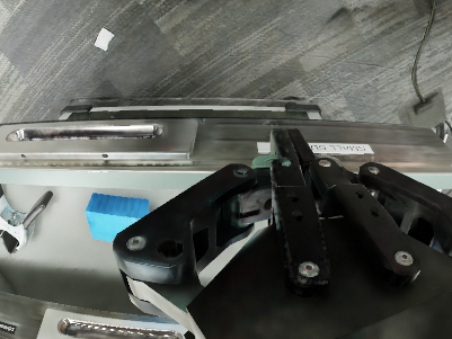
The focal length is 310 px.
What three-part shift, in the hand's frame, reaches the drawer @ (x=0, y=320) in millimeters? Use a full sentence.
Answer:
Expressed in the hand's own frame, the displacement to the drawer @ (x=0, y=320) is 333 mm to the left, 228 mm down and 15 mm forward.
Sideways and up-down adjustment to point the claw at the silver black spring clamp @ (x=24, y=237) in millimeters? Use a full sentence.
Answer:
To aim the arm at the silver black spring clamp @ (x=24, y=237), jog it 291 mm to the left and 153 mm down.
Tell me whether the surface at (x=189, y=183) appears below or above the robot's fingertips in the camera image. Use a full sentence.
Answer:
The surface at (x=189, y=183) appears below the robot's fingertips in the camera image.
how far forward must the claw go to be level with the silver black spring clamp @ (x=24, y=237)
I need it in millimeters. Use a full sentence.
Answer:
Looking down the gripper's axis, the fingertips are behind the silver black spring clamp @ (x=24, y=237) by 98 mm.
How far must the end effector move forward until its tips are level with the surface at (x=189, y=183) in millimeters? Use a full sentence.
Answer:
Looking down the gripper's axis, the fingertips are behind the surface at (x=189, y=183) by 28 mm.
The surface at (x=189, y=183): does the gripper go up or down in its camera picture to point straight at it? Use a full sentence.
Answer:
To point right at the surface at (x=189, y=183), the image-frame shift for the gripper is down.
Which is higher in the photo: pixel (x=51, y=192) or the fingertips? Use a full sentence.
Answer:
The fingertips are higher in the photo.
